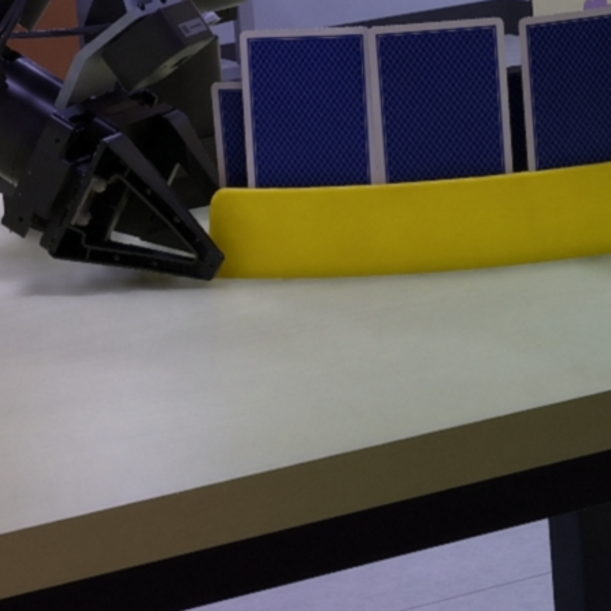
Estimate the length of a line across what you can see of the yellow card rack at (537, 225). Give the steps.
Actual size ≈ 4.5 cm
Opposite edges: (428, 180), (435, 272)
Apparent size = √((435 - 428)² + (272 - 180)²) = 92 px
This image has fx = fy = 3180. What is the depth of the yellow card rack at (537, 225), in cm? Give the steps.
Depth = focal length · actual size / apparent size = 3180 · 4.5 / 92 = 155.5 cm
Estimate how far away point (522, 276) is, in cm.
150.6
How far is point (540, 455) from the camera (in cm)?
128.9
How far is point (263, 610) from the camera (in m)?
3.303
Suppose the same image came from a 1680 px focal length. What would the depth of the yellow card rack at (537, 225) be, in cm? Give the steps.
Depth = focal length · actual size / apparent size = 1680 · 4.5 / 92 = 82.2 cm
